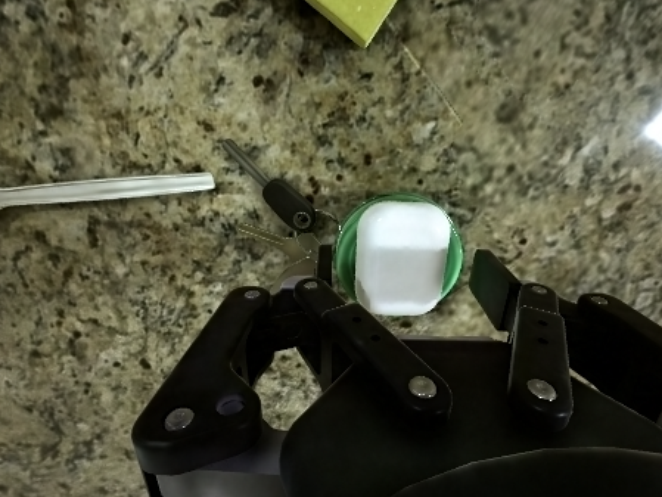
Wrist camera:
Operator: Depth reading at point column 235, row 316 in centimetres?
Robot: 10.1 cm
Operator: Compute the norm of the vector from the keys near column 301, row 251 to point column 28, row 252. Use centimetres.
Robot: 15.9 cm
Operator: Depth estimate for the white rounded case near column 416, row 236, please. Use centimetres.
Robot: 15.3 cm
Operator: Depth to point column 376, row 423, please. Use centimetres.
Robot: 7.0 cm
